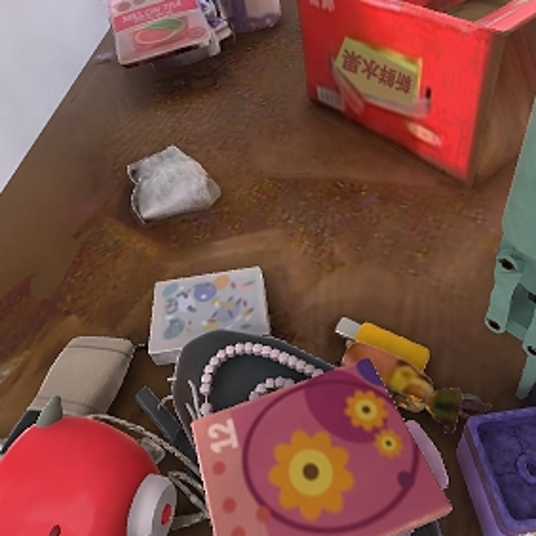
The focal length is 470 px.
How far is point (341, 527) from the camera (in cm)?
17.5
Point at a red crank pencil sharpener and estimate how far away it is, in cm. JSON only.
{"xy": [94, 500], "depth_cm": 19.4}
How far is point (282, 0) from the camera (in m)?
0.65
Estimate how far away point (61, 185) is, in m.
0.46
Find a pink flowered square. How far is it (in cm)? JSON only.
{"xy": [310, 451], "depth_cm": 19.5}
